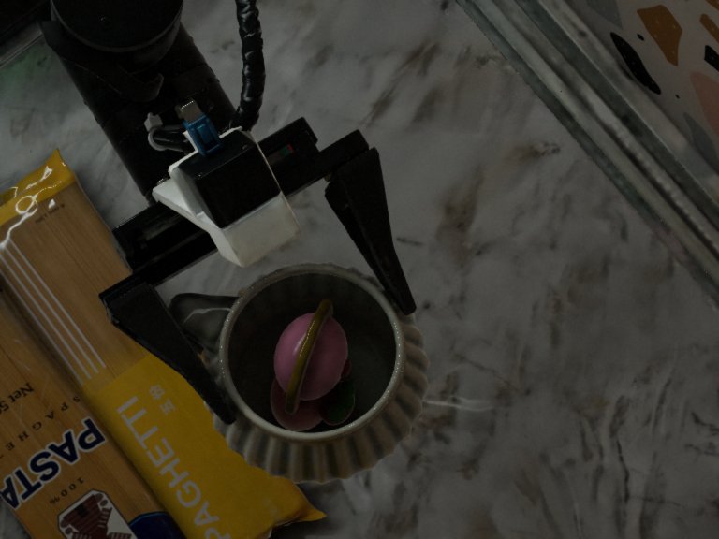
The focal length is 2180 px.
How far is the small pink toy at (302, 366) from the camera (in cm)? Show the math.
True size: about 3.5 cm
Opposite edges: (275, 372), (349, 358)
Size in pixels = sqrt((349 - 275)^2 + (372 - 358)^2) = 75 px
Distance from the camera = focal length * true size / size in pixels = 2180 * 3.5 / 75 = 101.7 cm
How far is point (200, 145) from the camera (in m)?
0.897
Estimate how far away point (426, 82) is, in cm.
138.9
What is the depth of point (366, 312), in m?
1.067
